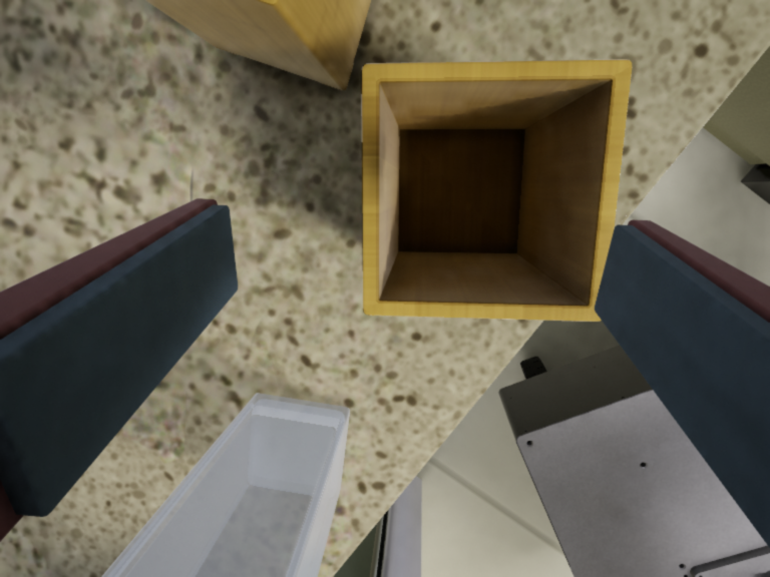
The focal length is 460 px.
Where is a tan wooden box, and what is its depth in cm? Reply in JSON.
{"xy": [473, 197], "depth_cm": 28.3}
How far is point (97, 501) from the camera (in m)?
0.36
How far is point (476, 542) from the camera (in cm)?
129.8
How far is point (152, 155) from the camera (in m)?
0.30
